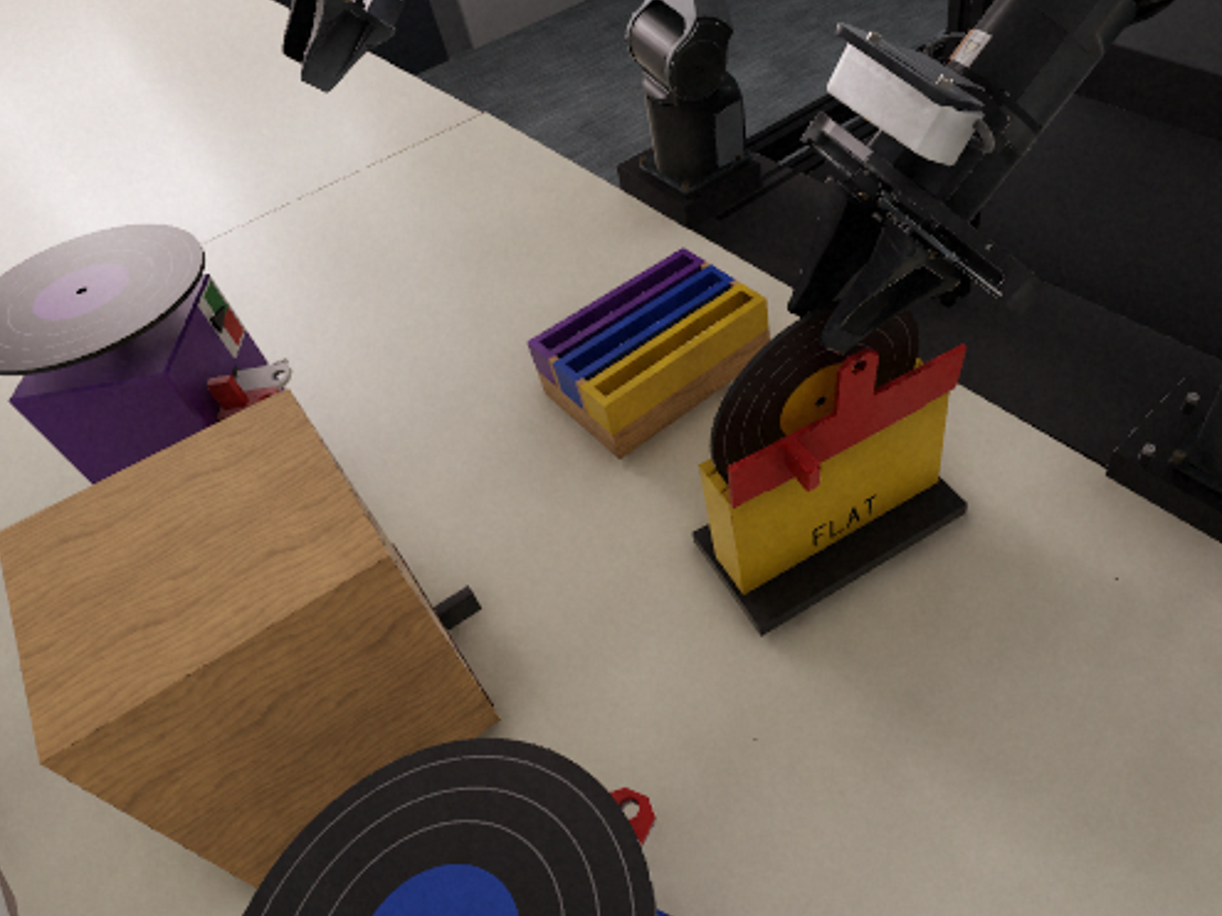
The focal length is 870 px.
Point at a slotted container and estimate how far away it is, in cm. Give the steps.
Location: (635, 354)
Edge pixels: (560, 409), (740, 284)
Size in pixels = √((740 − 560)² + (409 − 284)²) = 219 px
Physical size ≈ 18.3 cm
Distance = focal length × physical size / size in pixels = 870 × 18.3 / 219 = 72.7 cm
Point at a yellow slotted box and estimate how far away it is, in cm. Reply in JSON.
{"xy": [796, 485], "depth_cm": 53.5}
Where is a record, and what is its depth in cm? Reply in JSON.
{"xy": [102, 297], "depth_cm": 55.6}
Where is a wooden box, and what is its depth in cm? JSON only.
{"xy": [156, 588], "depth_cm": 41.2}
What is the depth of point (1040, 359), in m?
0.731
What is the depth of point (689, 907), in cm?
46.7
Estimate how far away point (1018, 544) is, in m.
0.606
